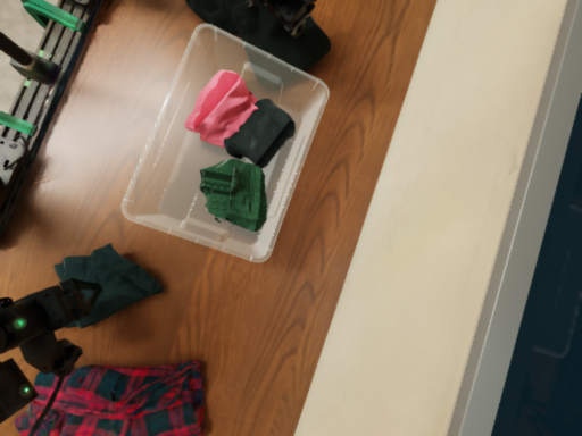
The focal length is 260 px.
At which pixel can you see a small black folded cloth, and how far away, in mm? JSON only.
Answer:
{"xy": [262, 139], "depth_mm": 542}

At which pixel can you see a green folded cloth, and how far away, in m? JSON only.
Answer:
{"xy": [232, 196], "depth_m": 0.511}

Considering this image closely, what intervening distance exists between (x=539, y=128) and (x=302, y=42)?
0.499m

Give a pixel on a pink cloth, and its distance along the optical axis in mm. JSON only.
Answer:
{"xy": [218, 98], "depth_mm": 539}

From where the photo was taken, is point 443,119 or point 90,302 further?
point 443,119

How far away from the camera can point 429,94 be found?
0.608 meters

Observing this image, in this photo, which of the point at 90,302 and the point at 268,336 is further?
the point at 268,336

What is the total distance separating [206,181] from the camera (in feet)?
1.750

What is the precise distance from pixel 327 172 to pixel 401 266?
11.78 inches

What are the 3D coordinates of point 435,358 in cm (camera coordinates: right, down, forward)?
(20.2, 19.6, 35.9)

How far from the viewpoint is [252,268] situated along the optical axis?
62.7 centimetres

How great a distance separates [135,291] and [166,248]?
0.349ft

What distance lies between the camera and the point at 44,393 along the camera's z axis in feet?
1.659

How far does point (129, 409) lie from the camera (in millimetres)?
536

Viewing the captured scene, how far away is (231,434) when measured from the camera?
616 mm

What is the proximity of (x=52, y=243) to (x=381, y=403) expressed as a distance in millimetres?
702

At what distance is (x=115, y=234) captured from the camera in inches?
22.17

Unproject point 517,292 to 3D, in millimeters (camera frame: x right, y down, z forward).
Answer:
(274, 90, 312)

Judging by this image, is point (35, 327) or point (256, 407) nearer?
point (35, 327)

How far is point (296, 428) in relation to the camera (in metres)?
0.651
